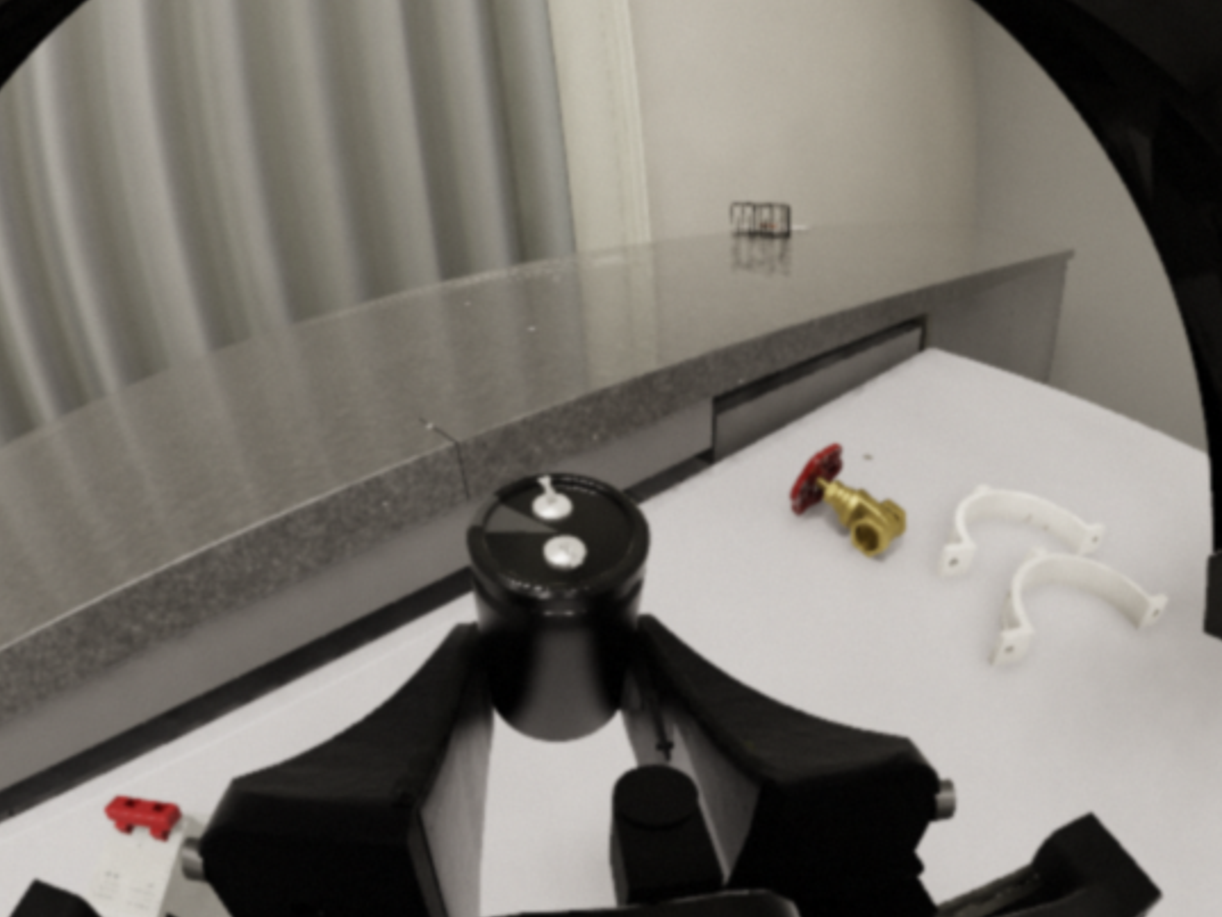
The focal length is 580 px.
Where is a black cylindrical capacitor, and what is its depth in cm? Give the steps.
Pixel: (535, 626)
Endpoints: (475, 607), (638, 607)
Size in pixels = 638 - 475 = 163 px
True size ~ 2.5 cm
Depth = focal length * true size / size in pixels = 580 * 2.5 / 163 = 8.9 cm
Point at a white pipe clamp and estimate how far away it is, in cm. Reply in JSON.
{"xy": [1059, 569], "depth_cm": 25.7}
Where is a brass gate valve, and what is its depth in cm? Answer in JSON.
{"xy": [865, 533], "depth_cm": 31.9}
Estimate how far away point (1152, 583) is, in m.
0.240
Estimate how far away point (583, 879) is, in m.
0.183
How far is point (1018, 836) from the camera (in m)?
0.155
